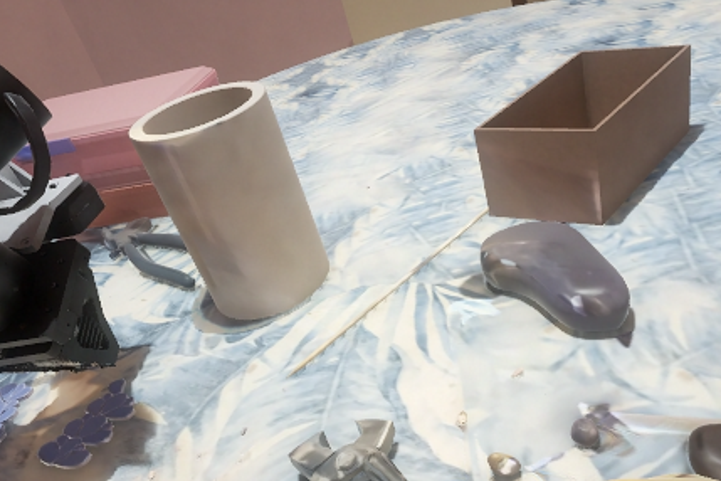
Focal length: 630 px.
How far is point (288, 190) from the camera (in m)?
0.469
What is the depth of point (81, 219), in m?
0.414
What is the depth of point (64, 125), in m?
0.702
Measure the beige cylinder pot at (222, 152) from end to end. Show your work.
Physical size ~ 18.3 cm
Opposite edges: (187, 94), (293, 306)
Size in pixels = sqrt((293 - 187)**2 + (306 - 94)**2) = 237 px
